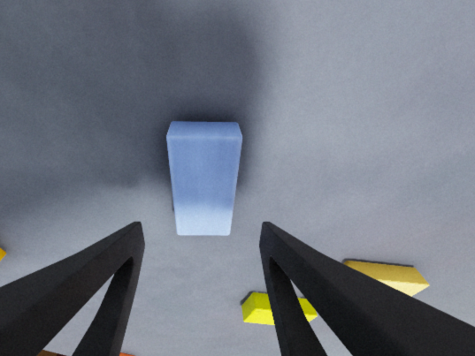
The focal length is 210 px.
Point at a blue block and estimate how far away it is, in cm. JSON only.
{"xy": [195, 175], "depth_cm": 9.4}
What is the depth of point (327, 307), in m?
0.045
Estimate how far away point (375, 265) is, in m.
0.164
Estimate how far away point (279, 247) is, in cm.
6.9
